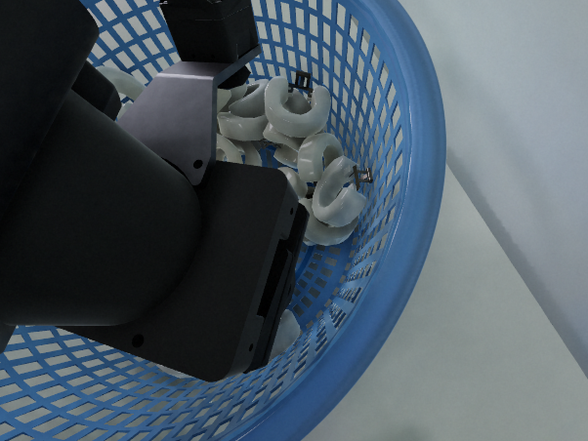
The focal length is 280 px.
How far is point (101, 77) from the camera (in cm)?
6.5
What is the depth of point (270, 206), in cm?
8.7
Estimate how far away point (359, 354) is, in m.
0.084
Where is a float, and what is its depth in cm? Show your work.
Position in the image: (325, 188)
Edge pixels: (327, 223), (356, 162)
Size in pixels = √((356 − 327)² + (223 − 162)²) = 68 px
True size ≈ 4.1 cm
Depth = focal length × true size / size in pixels = 280 × 4.1 / 68 = 16.9 cm
